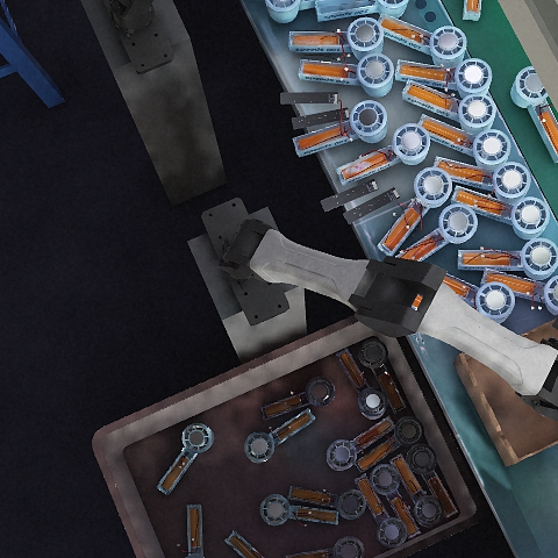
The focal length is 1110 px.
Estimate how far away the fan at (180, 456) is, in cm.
219.0
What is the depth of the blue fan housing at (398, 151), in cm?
177.4
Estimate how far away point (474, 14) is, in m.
1.833
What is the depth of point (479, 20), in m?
1.857
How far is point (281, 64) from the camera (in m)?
1.834
